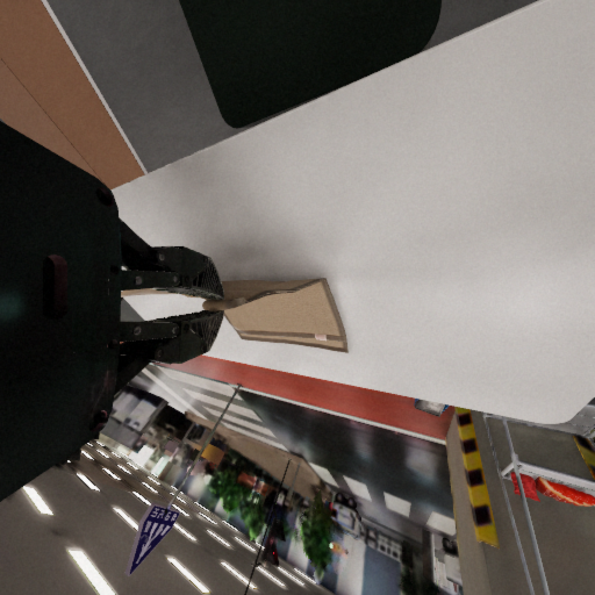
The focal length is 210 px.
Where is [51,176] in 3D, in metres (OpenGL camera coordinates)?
(-0.061, 0.030, -0.052)

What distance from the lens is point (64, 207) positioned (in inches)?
2.15

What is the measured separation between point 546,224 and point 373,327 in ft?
0.85

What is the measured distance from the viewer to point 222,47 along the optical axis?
0.58 metres

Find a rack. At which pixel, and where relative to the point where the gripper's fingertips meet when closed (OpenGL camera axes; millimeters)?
(572, 481), offset (1495, -945, -884)

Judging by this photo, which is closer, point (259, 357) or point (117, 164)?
point (259, 357)

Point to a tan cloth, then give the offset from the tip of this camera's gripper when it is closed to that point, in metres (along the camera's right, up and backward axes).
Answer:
(310,306), offset (0.103, -0.011, -0.226)

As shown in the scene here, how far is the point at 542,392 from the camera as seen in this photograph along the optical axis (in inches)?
14.40

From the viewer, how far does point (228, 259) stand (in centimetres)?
44.1

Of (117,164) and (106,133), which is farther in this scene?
(117,164)

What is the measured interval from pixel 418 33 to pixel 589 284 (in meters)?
0.59

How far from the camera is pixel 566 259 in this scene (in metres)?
0.24

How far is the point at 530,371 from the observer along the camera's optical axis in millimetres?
348

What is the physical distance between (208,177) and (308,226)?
0.588 ft

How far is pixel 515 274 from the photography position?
0.874 feet

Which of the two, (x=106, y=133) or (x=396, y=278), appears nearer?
(x=396, y=278)

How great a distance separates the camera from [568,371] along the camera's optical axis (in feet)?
1.06

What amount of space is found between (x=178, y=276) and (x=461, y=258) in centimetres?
32.8

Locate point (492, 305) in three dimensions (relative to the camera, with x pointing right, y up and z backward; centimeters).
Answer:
(28.0, -1.1, -30.1)
